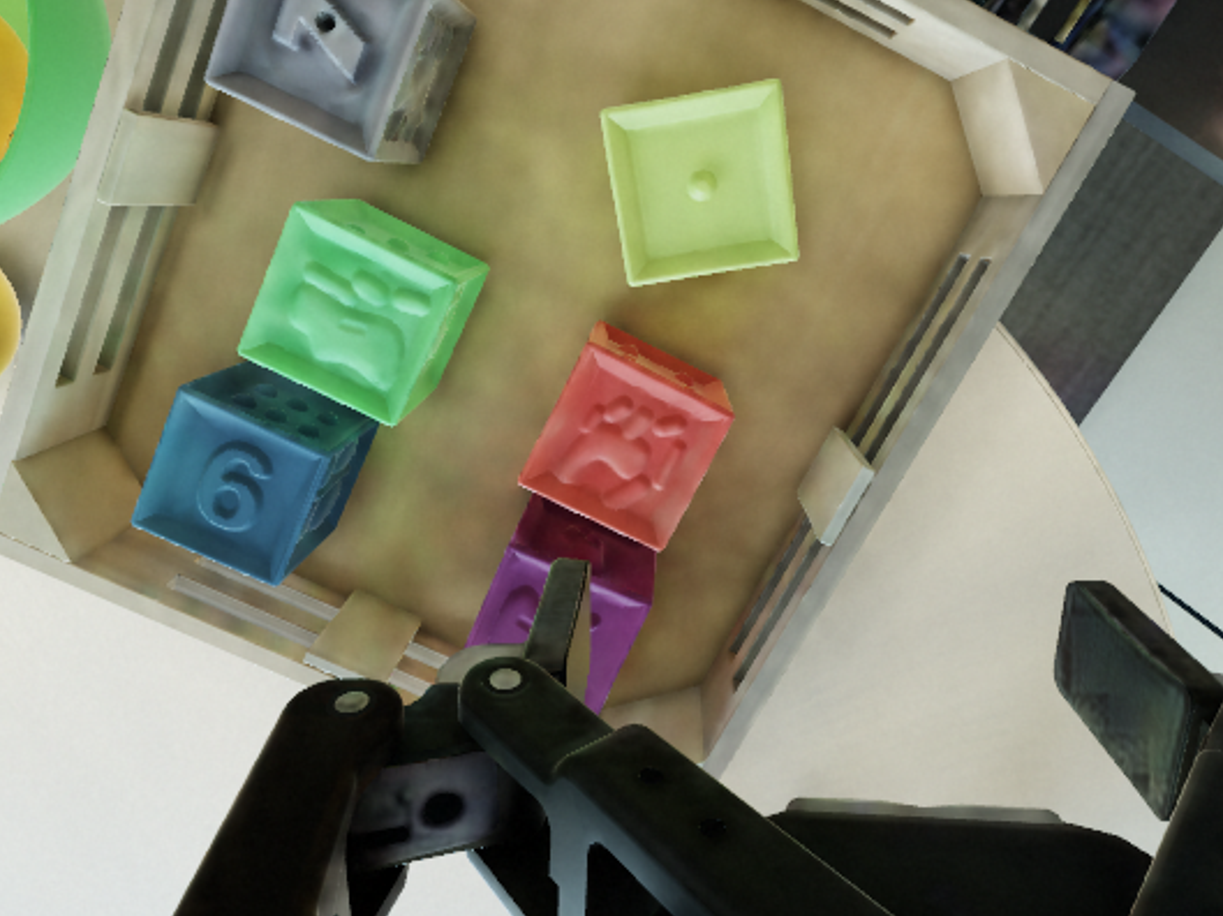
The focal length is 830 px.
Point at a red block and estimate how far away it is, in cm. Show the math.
Location: (625, 436)
Endpoints: (557, 401), (705, 475)
Apparent size = sqrt((705 - 557)^2 + (475 - 401)^2) = 165 px
True size: about 5.4 cm
Depth = focal length * true size / apparent size = 830 * 5.4 / 165 = 27.2 cm
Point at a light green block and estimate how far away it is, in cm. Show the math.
Location: (694, 216)
Endpoints: (689, 95), (719, 272)
Apparent size = sqrt((719 - 689)^2 + (272 - 95)^2) = 180 px
True size: about 5.3 cm
Depth = focal length * true size / apparent size = 830 * 5.3 / 180 = 24.4 cm
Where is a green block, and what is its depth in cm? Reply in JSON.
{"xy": [387, 318], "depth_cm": 26.6}
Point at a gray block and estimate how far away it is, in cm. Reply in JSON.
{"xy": [334, 3], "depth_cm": 24.3}
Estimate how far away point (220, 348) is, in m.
0.323
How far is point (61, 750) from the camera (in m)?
0.375
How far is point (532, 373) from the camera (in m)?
0.323
